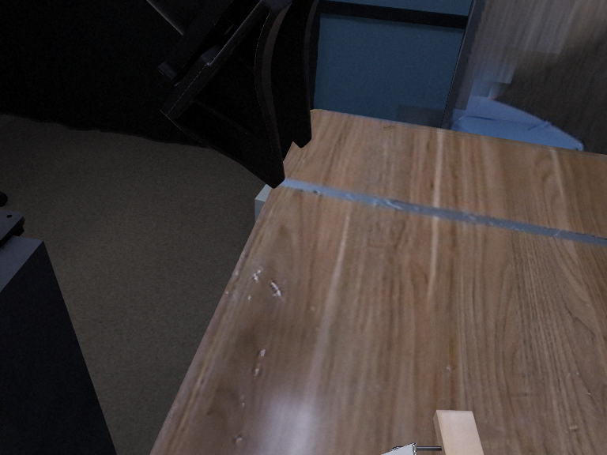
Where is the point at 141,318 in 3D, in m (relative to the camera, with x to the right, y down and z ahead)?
(-0.492, 0.276, 1.619)

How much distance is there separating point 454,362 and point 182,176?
1.832m

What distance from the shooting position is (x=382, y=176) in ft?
2.469

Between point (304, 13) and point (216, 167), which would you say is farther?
point (216, 167)

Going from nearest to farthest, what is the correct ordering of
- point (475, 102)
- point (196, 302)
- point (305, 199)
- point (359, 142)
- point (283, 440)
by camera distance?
point (283, 440), point (305, 199), point (359, 142), point (196, 302), point (475, 102)

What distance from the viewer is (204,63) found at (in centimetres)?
29.0

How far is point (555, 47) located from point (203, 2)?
185.5cm

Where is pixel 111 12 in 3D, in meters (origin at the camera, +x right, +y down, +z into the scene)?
(-0.740, -0.829, 2.057)

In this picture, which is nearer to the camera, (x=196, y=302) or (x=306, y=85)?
(x=306, y=85)

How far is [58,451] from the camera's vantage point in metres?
0.728

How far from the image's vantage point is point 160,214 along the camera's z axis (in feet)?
6.569

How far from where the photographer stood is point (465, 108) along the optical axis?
2033mm

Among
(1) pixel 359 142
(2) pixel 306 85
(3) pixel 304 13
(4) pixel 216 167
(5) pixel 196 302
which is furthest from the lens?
(4) pixel 216 167

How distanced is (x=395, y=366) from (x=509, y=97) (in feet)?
5.653

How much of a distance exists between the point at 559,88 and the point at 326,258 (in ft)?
5.453

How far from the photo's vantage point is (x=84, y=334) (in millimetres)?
1563

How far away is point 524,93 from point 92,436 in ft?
5.874

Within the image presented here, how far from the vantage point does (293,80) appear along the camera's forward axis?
371mm

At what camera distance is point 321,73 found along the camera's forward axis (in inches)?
79.57

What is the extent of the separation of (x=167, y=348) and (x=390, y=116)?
120.1 cm

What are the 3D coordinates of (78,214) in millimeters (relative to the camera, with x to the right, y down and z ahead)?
(-831, -48, 1976)

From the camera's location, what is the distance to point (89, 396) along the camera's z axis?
0.798 m

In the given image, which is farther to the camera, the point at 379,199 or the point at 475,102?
the point at 475,102
